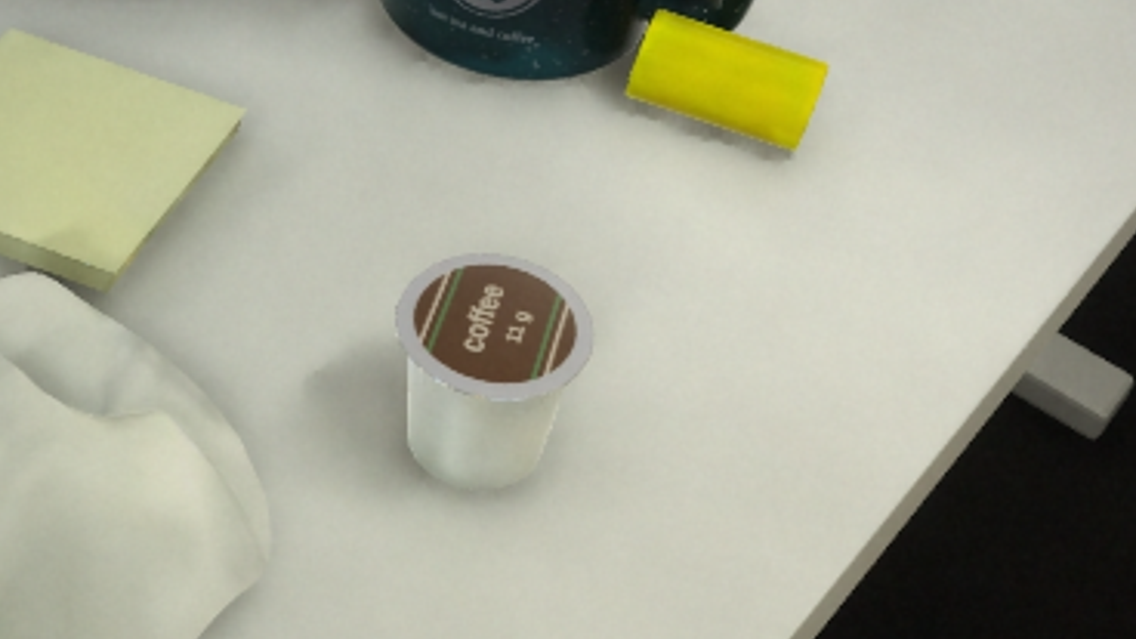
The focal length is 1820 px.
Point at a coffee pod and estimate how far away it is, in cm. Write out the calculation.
Location: (452, 334)
Opposite edges: (493, 253), (493, 490)
Apparent span = 490 - 253 = 237 px
True span ~ 6.2 cm
Depth = focal length * true span / apparent span = 1820 * 6.2 / 237 = 47.6 cm
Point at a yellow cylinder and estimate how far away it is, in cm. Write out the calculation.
Location: (733, 91)
Opposite edges: (639, 50), (814, 108)
Apparent span = sqrt((814 - 639)**2 + (108 - 50)**2) = 184 px
True span ~ 5.9 cm
Depth = focal length * true span / apparent span = 1820 * 5.9 / 184 = 58.4 cm
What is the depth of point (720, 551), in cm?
47.9
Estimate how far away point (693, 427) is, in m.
0.51
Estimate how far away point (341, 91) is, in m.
0.58
